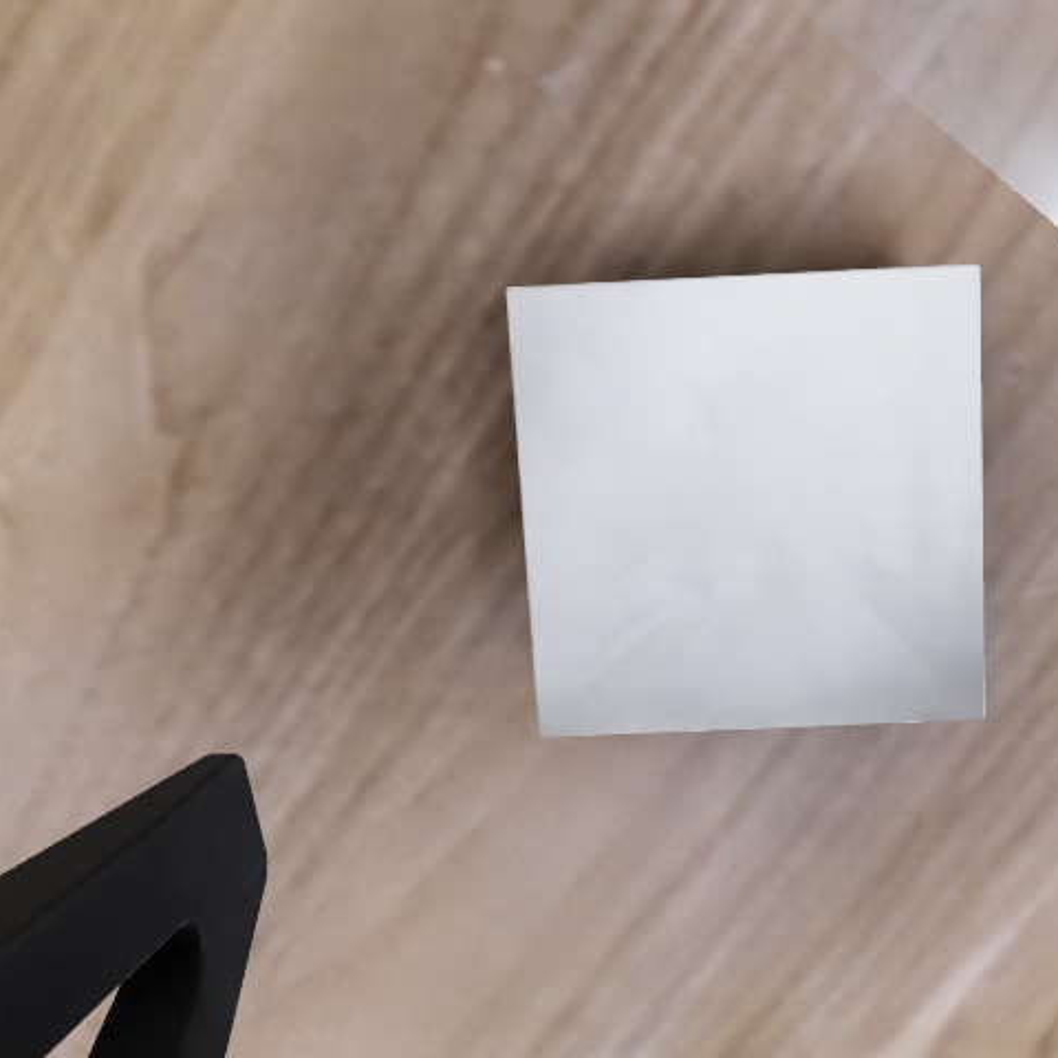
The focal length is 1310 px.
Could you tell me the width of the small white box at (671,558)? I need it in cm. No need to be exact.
5
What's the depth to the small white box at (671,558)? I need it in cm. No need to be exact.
15
